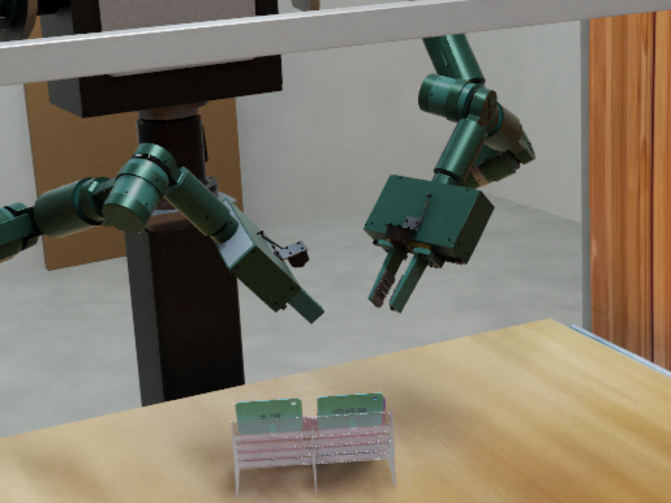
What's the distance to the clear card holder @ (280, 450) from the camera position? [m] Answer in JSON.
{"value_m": 1.63}
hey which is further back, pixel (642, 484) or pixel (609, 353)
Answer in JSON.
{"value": "pixel (609, 353)"}
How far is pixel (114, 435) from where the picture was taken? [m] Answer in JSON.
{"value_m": 1.79}
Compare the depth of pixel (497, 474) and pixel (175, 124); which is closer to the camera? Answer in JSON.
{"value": "pixel (497, 474)"}
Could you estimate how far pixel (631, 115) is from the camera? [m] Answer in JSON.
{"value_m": 2.01}
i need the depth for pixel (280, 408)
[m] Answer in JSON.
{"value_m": 1.55}
